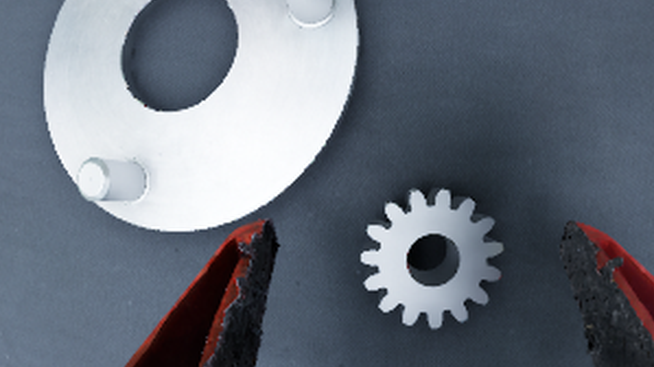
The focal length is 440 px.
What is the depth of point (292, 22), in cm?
15.2
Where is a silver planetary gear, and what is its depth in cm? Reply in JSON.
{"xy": [431, 285], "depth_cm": 12.2}
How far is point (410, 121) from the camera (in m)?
0.153
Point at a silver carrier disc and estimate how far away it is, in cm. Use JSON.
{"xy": [169, 186], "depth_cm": 14.7}
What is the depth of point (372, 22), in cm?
15.9
